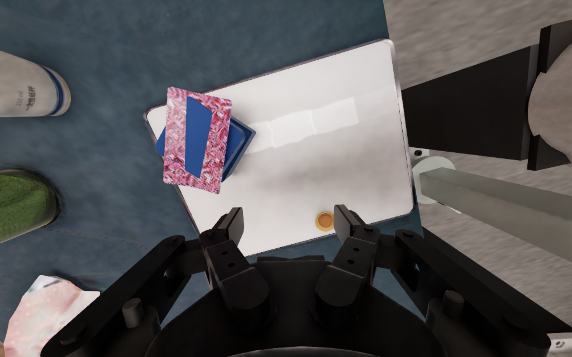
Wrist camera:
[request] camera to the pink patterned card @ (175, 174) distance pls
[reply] Close to 0.178 m.
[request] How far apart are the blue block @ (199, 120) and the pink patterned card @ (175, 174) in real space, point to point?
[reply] It's about 0.058 m.
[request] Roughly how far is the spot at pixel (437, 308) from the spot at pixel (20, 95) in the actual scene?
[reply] Approximately 0.346 m.
